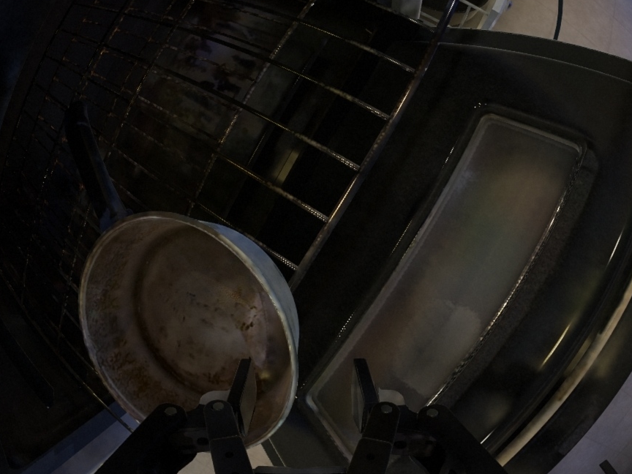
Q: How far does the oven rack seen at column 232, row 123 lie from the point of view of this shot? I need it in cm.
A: 30.9
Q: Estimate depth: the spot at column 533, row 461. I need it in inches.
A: 7.2
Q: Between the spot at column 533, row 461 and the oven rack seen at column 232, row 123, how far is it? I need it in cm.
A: 45.0
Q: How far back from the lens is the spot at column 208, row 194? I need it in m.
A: 0.493
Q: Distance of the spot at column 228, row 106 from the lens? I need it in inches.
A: 12.3
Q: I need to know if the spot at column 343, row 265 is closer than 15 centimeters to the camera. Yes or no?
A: No
